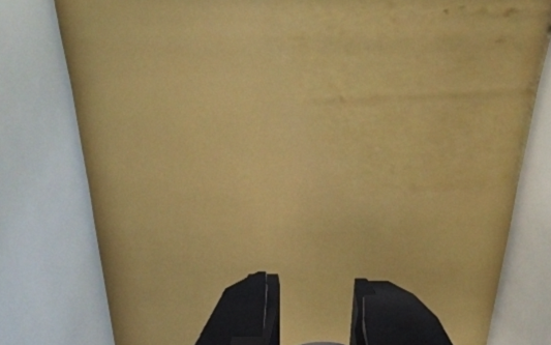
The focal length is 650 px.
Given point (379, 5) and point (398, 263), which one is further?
point (398, 263)

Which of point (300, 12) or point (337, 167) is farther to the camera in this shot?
point (337, 167)

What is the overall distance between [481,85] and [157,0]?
102mm

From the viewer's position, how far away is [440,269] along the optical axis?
235 mm

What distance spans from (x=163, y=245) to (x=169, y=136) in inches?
1.64

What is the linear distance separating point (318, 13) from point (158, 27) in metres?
0.048

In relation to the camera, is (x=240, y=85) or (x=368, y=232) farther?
(x=368, y=232)

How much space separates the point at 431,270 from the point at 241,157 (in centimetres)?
8.2

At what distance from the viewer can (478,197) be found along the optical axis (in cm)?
22.3

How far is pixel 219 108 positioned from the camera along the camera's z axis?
209 mm

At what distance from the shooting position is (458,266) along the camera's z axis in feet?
0.769

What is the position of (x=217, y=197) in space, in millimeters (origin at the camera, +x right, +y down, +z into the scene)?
(-20, 9, 223)

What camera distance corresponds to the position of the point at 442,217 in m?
0.226

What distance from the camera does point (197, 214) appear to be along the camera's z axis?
0.739 ft

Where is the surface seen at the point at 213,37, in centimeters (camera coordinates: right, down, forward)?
(-1.9, -4.0, 19.8)

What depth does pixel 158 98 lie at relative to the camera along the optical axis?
208mm

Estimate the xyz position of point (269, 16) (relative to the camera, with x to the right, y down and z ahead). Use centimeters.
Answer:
(-0.2, -4.6, 19.5)

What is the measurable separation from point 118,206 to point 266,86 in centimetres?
6.7

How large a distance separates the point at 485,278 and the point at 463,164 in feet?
0.158

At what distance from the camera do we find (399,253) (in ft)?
0.761

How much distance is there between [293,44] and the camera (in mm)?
199
